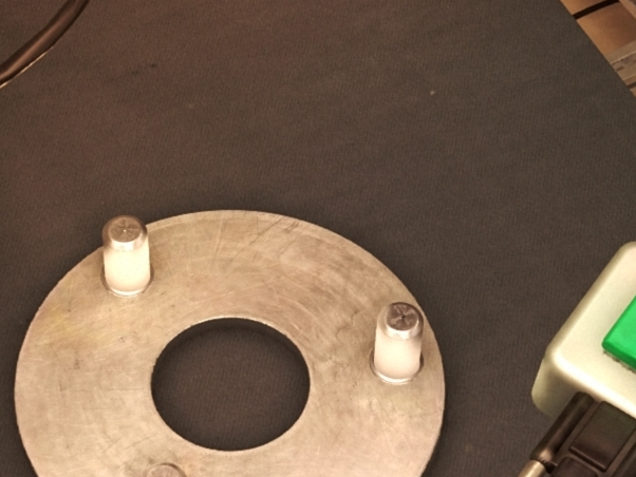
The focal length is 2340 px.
### Please report the distance between the lens and the surface at (310,252).
78 cm

### distance from camera to the surface at (340,121)?
82 cm

### Measured from the camera, is the surface at (134,26) farther than the surface at (145,468)? Return a boolean.
true

